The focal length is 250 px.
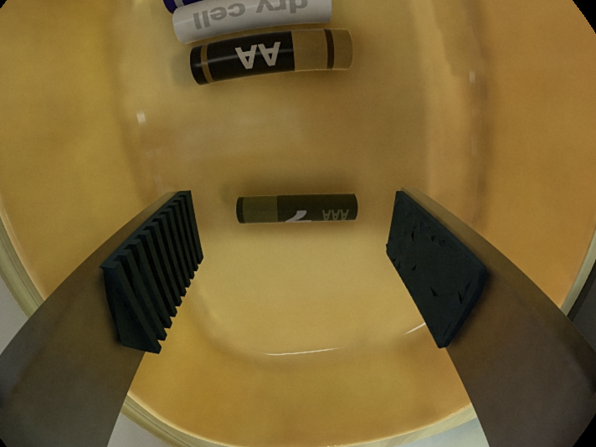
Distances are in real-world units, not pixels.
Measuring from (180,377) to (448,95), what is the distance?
170 millimetres

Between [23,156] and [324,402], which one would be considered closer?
[23,156]

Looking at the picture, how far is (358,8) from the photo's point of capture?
0.063 meters

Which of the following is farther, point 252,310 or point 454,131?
point 252,310

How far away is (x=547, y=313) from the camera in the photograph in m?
0.021

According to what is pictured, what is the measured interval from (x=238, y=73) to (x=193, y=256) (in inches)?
2.29

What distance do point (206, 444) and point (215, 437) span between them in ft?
1.112

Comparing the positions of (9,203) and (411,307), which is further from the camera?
(411,307)

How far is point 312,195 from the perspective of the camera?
0.290 ft

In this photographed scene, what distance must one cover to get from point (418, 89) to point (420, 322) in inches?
4.96

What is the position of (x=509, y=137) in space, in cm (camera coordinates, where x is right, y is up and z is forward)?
(8.2, 3.3, 6.7)

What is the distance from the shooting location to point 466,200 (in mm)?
96

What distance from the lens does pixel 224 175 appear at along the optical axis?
9.0cm

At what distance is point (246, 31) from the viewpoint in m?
0.067

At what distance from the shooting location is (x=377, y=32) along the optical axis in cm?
6.7

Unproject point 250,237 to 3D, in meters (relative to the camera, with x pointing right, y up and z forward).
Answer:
(-0.020, -0.006, 0.102)

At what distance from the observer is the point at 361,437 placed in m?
0.091

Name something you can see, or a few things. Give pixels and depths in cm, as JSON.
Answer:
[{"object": "white battery", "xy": [299, 2], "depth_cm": 5.3}, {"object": "small dark battery", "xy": [259, 208], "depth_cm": 8.6}]
